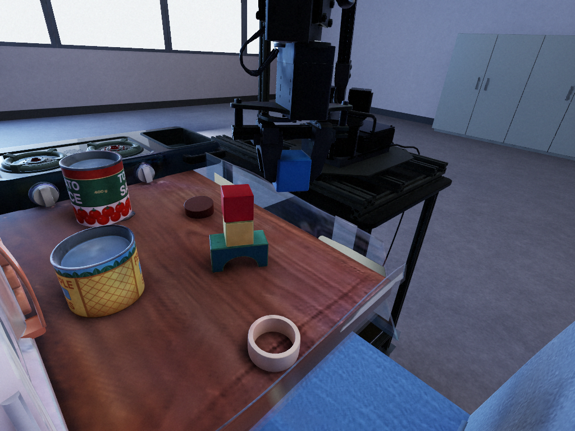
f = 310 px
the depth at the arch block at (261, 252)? Maybe 33.7 cm.
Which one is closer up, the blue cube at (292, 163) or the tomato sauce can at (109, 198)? Should be the blue cube.
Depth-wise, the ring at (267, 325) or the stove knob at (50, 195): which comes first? It's the ring.
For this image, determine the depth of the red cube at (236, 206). I'd say 30.5 cm.
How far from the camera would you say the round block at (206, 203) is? Looks like 44.1 cm.
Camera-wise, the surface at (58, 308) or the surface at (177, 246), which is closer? Closer: the surface at (58, 308)
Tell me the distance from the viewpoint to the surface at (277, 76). Looks like 24.1 cm.
